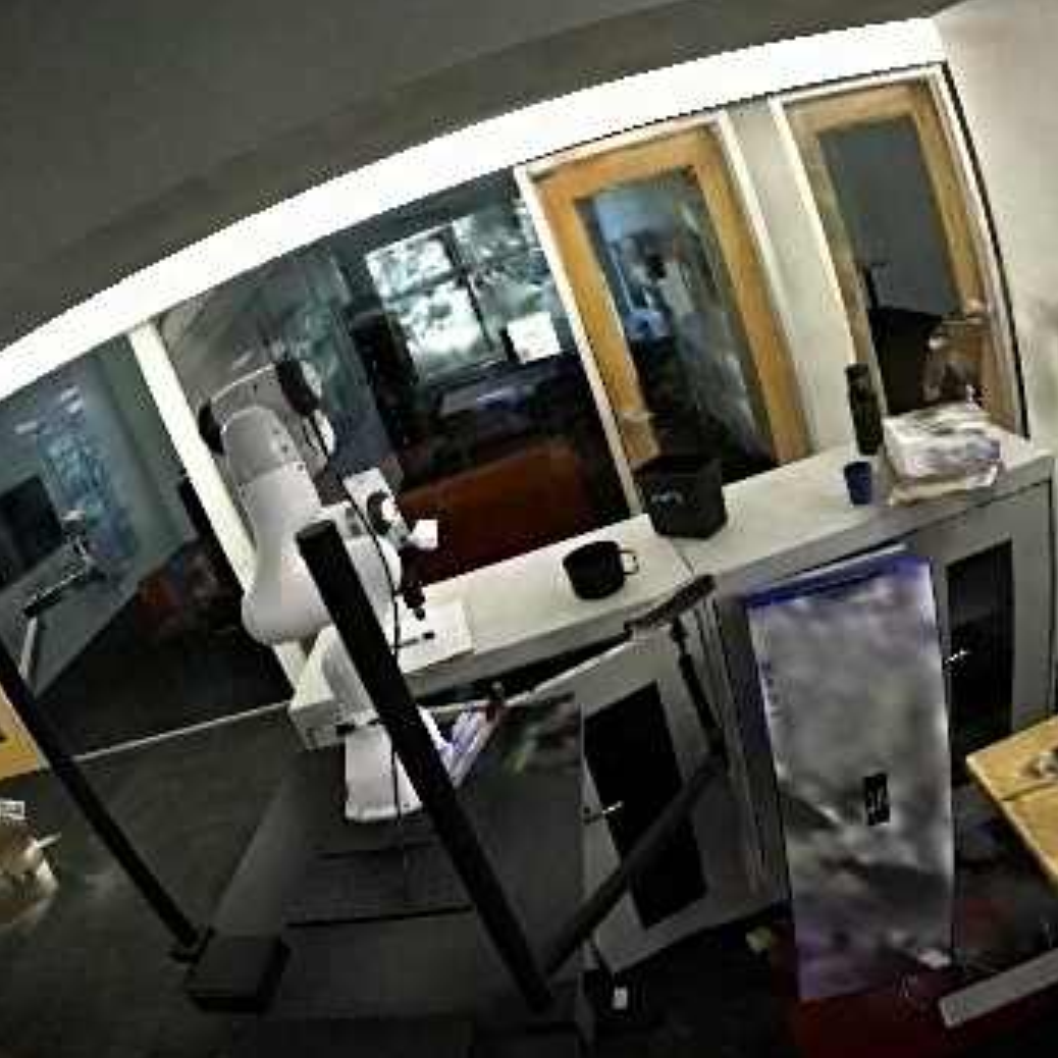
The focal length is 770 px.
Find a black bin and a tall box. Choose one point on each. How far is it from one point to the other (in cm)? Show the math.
Black bin: pixel (674, 503), depth ≈ 164.3 cm
Tall box: pixel (879, 787), depth ≈ 138.8 cm
Gap in the image plane ≈ 73.4 cm
Depth gap = 164.3 - 138.8 = 25.5 cm
Total distance = √(gap in the image plane² + depth gap²) = √(73.4² + 25.5²) = 77.7 cm
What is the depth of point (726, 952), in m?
1.754
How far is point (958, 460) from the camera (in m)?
1.348
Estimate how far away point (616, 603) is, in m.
1.542
